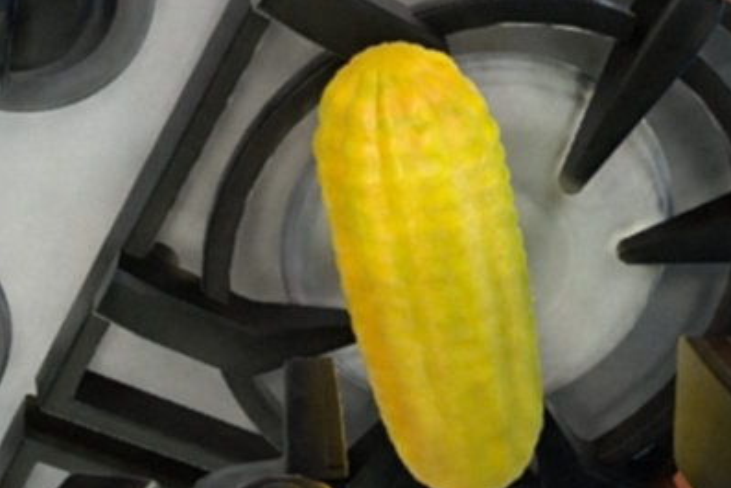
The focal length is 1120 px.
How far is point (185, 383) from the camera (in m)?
0.239
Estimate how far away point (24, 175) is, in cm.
21.2
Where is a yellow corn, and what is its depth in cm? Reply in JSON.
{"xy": [448, 310], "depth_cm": 17.8}
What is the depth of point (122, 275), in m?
0.203
